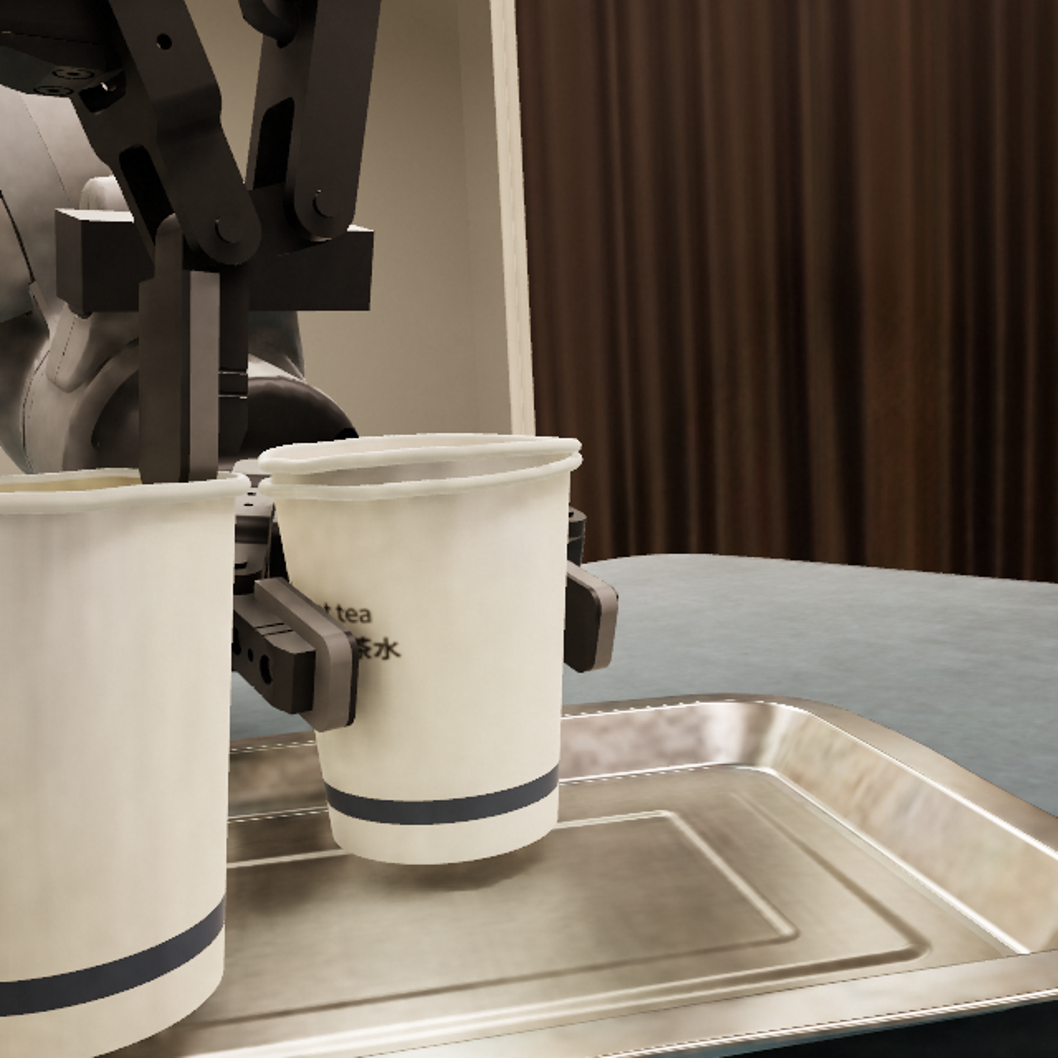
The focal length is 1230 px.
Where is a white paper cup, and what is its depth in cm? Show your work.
Position in the image: (495, 597)
Edges: (420, 481), (453, 862)
Span in the image = √((453 − 420)² + (862 − 481)²) = 382 px
Actual span ≈ 8.6 cm
Distance from the camera = focal length × actual span ÷ span in the image = 1230 × 8.6 ÷ 382 = 27.7 cm
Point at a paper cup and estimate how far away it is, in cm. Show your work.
Position in the image: (427, 463)
Edges: (261, 469), (580, 444)
Span in the image = √((580 − 261)² + (469 − 444)²) = 320 px
Actual span ≈ 7.0 cm
Distance from the camera = focal length × actual span ÷ span in the image = 1230 × 7.0 ÷ 320 = 26.9 cm
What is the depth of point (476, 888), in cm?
27.5
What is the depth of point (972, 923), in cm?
24.5
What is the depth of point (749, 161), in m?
1.038
